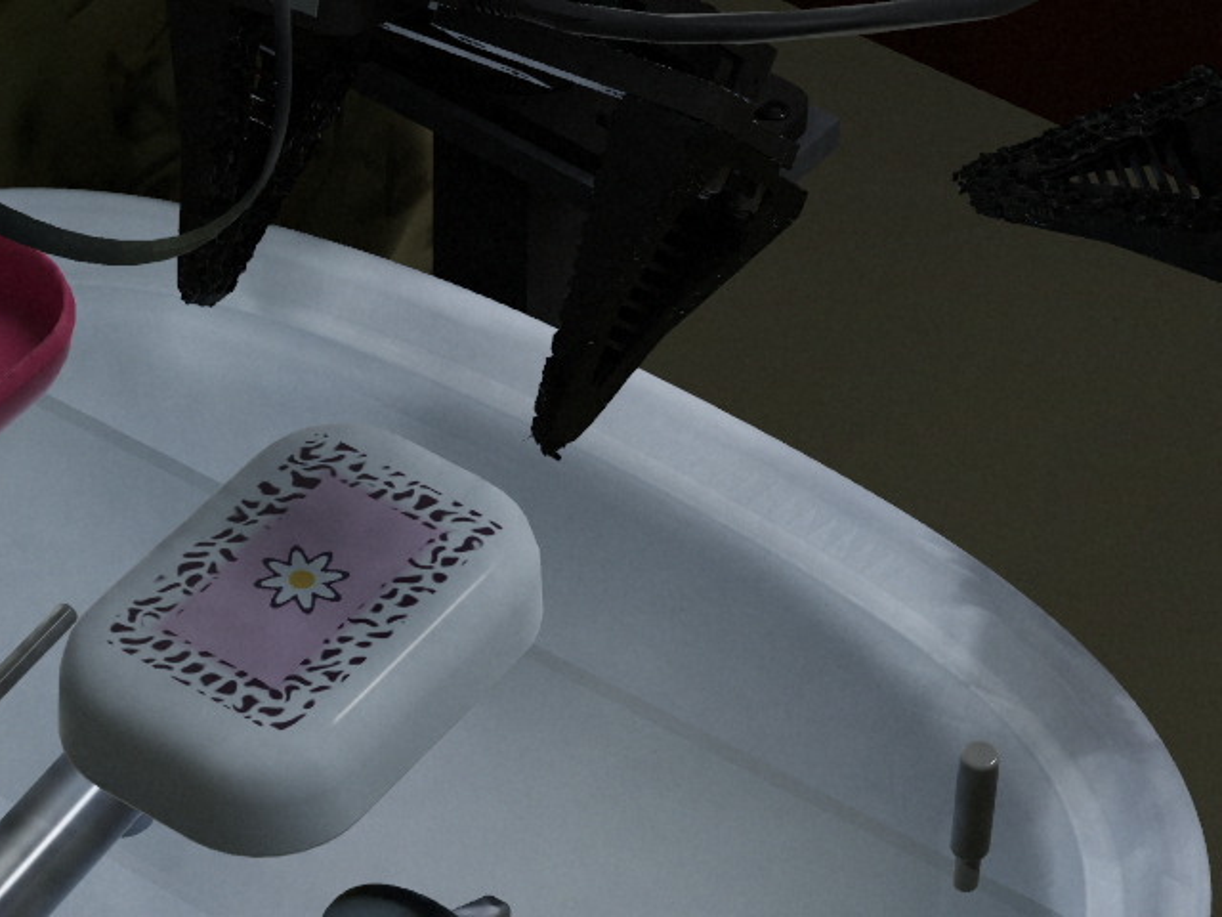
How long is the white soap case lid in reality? 11.6 centimeters
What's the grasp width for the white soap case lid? 8.0 centimeters
